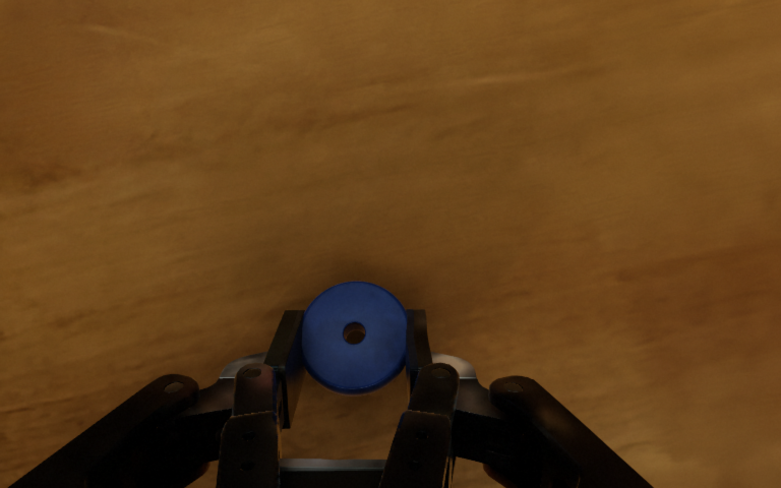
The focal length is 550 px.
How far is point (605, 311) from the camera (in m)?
0.21
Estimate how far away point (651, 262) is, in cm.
21.0
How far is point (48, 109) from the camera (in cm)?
21.2
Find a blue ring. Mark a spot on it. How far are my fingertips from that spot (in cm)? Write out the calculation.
Where the fingertips would meet: at (356, 332), depth ≈ 19.3 cm
Blue ring: at (334, 373), depth ≈ 17.5 cm
Ahead = object depth - fingertip depth = 17.5 - 19.3 = -1.8 cm
Right of the fingertips ≈ -0.6 cm
Down from the fingertips ≈ 1.0 cm
Total distance = √(ahead² + right² + down²) = √((-1.8)² + (-0.6)² + 1.0²) = 2.1 cm
